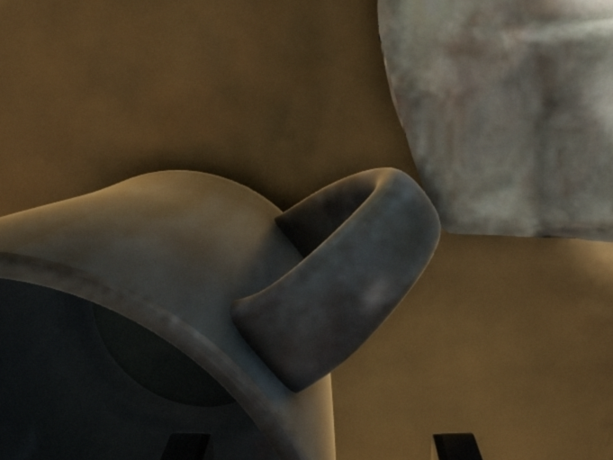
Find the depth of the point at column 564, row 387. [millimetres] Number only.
161

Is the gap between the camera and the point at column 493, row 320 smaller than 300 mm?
Yep

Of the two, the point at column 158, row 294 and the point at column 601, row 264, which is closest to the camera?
point at column 158, row 294

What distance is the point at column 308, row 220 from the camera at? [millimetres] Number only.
131

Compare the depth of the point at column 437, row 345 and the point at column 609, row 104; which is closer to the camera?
point at column 609, row 104

